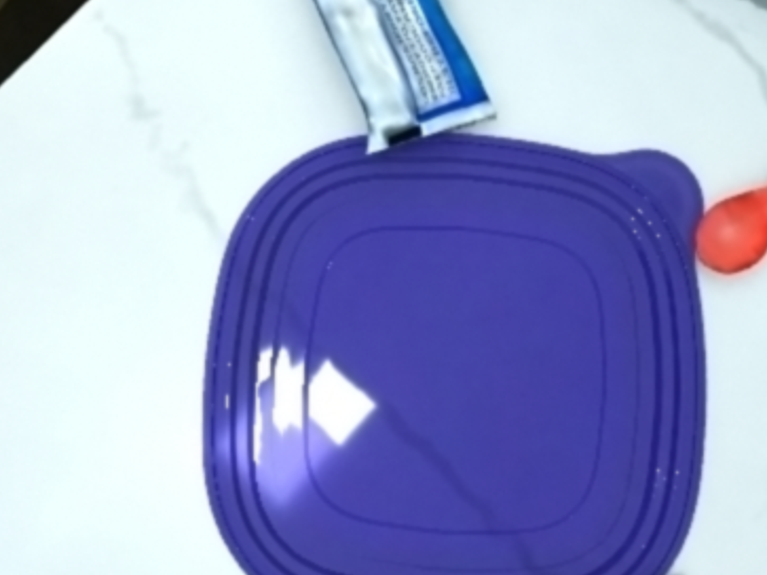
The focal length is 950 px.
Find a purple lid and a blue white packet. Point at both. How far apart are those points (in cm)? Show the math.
Purple lid: at (522, 464), depth ≈ 32.4 cm
Blue white packet: at (436, 89), depth ≈ 34.8 cm
Gap across the image ≈ 13.3 cm
Depth gap = 34.8 - 32.4 = 2.4 cm
Distance = √(gap across the image² + depth gap²) = √(13.3² + 2.4²) = 13.5 cm
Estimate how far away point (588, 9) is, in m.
0.37
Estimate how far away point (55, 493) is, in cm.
32.4
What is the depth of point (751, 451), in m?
0.33
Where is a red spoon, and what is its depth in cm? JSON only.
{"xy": [732, 246], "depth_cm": 34.3}
